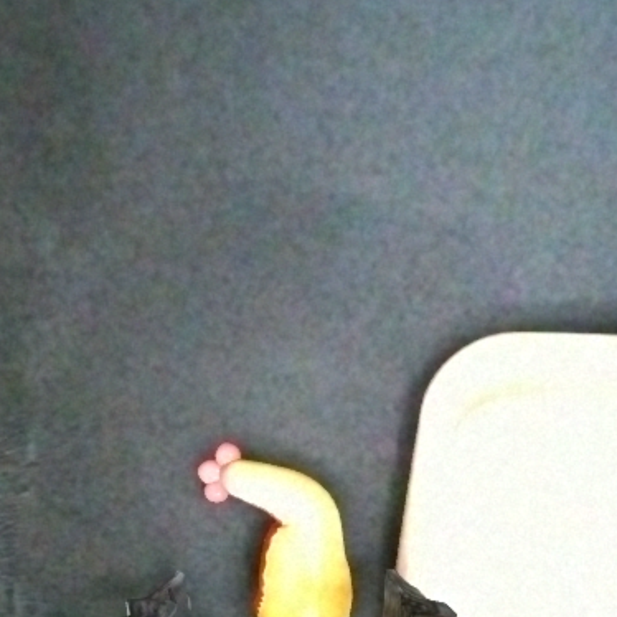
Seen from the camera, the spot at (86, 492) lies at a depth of 20cm.
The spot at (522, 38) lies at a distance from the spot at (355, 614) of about 16cm.
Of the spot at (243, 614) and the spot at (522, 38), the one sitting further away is the spot at (243, 614).
